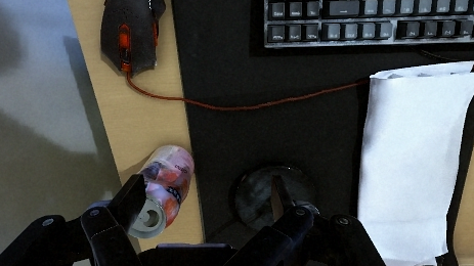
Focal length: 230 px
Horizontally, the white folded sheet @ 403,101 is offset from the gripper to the right.
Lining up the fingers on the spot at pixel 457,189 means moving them fourteen inches right and four inches down.
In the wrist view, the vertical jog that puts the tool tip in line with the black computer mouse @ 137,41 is four inches up.
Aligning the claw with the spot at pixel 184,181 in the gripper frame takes two inches left and three inches down.
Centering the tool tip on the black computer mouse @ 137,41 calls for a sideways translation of four inches left.
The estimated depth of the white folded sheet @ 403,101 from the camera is eleven inches.
